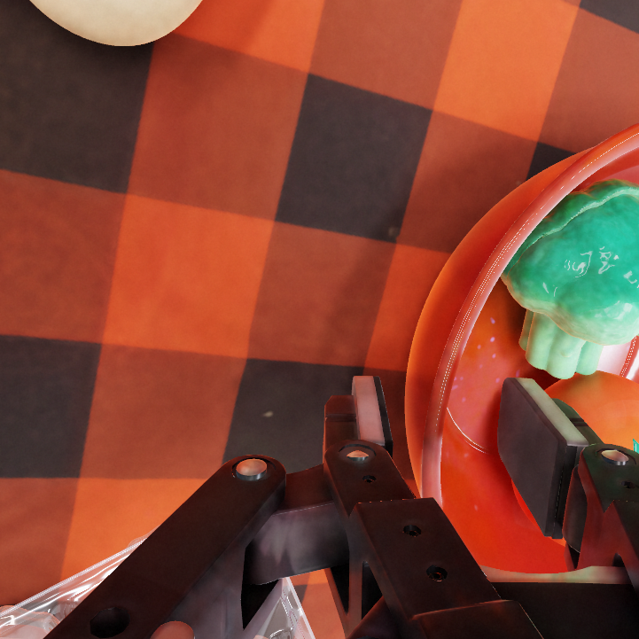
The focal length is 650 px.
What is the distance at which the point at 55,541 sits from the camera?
0.608 ft

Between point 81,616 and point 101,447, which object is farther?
point 101,447

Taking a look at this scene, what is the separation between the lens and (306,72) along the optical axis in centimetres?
17.4

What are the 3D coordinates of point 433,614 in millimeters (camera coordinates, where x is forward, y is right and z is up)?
(73, 13, -33)

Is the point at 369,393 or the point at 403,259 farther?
the point at 403,259

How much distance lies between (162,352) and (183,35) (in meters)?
0.082

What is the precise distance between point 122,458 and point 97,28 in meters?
0.114

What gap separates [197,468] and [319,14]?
0.133 meters

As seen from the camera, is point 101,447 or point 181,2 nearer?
point 181,2

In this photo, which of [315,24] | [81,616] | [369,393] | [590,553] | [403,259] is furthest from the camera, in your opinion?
[403,259]

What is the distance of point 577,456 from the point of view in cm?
12.9

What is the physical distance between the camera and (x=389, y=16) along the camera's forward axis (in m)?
0.178

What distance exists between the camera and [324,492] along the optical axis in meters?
0.117

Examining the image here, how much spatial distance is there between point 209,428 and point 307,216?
6.9 cm

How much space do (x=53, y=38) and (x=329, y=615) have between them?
20.1 centimetres

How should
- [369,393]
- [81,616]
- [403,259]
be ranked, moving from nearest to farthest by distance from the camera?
[81,616] → [369,393] → [403,259]

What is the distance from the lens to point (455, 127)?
19.6 centimetres

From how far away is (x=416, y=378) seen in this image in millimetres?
173

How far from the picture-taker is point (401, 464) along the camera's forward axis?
0.741 ft

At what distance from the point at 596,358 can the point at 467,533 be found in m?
0.070

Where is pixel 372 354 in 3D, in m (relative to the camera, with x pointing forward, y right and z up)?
(0.208, 0.017, -0.011)

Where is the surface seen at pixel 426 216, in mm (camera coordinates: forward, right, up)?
(201, 33, 32)

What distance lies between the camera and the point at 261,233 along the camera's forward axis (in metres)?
0.182
